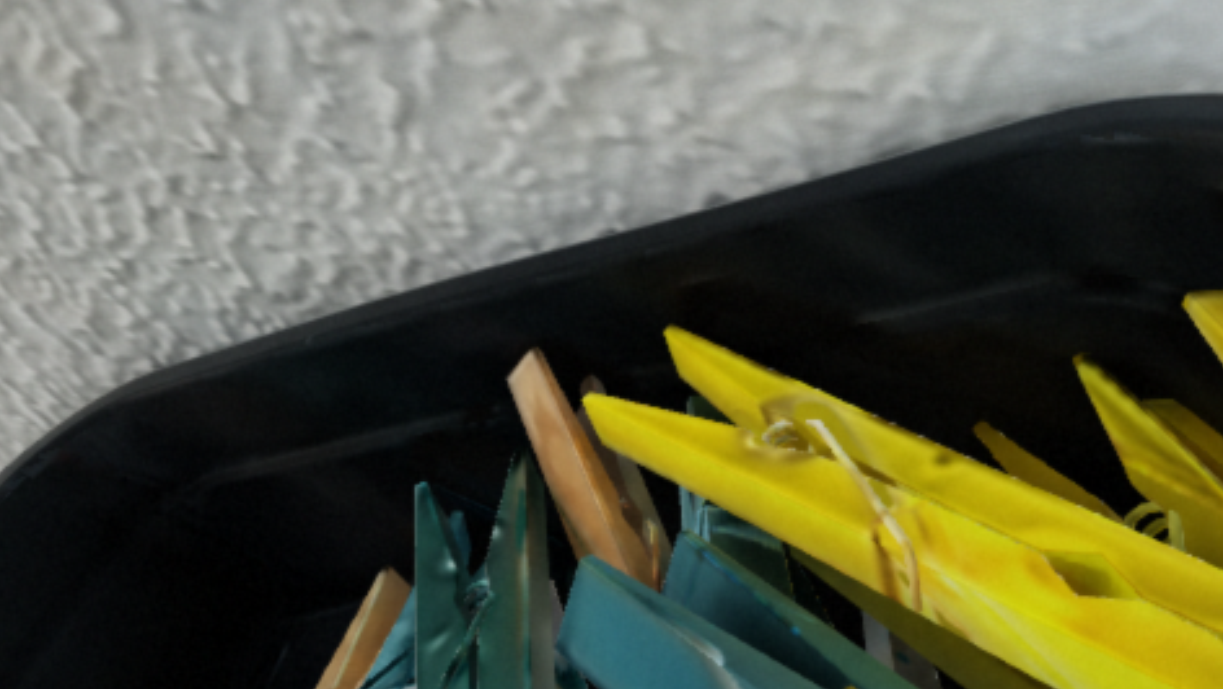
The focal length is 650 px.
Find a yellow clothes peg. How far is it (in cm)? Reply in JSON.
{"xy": [1102, 576], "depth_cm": 6.0}
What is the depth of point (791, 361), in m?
0.109
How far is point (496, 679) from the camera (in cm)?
7.9
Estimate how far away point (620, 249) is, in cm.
10.8
